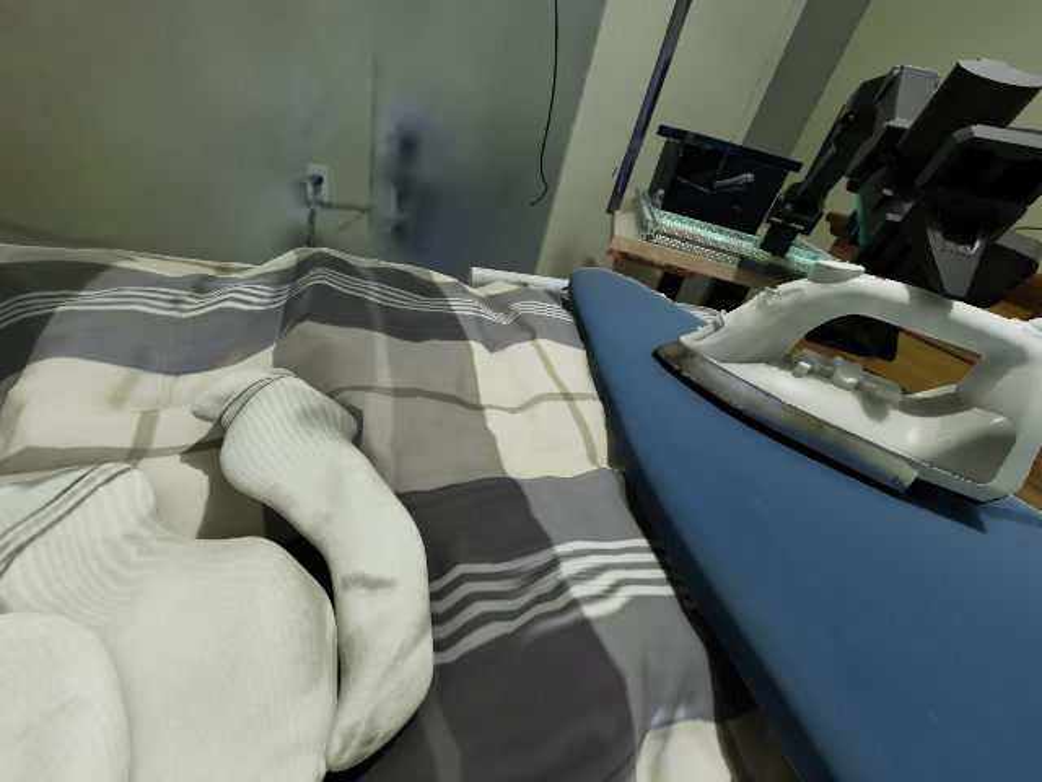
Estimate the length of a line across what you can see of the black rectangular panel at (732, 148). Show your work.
True size ≈ 38.6 cm
Edges: (658, 128), (800, 167)
Size in the image = sqrt((800 - 658)^2 + (167 - 128)^2) = 147 px
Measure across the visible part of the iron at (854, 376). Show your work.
True size ≈ 13.8 cm
Edges: (824, 463), (888, 280)
Size in the image = sqrt((888 - 824)^2 + (463 - 280)^2) = 194 px
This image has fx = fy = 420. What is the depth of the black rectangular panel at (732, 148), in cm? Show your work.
Depth = focal length * true size / size in the image = 420 * 38.6 / 147 = 110.3 cm
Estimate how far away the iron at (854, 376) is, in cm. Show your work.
Depth = focal length * true size / size in the image = 420 * 13.8 / 194 = 29.9 cm
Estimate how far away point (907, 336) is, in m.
1.425
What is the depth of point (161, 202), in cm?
130.5
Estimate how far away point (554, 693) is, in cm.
16.9
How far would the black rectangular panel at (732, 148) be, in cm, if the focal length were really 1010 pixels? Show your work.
Depth = focal length * true size / size in the image = 1010 * 38.6 / 147 = 265.2 cm
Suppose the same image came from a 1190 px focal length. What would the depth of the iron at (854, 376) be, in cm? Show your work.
Depth = focal length * true size / size in the image = 1190 * 13.8 / 194 = 84.6 cm
